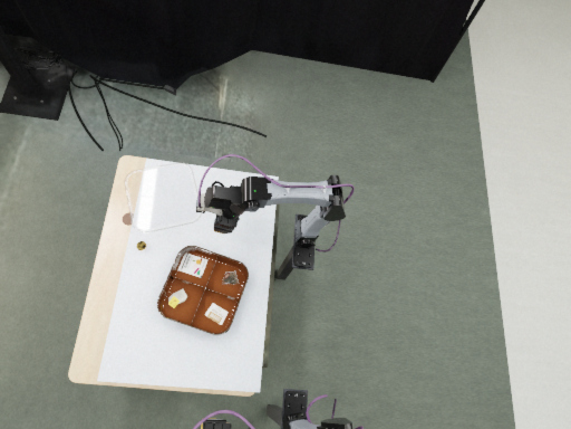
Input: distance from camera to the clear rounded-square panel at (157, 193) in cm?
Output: about 153 cm
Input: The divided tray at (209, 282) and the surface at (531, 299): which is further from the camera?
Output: the surface at (531, 299)
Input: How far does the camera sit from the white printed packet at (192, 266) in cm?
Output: about 145 cm
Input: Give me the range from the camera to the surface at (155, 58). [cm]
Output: about 220 cm
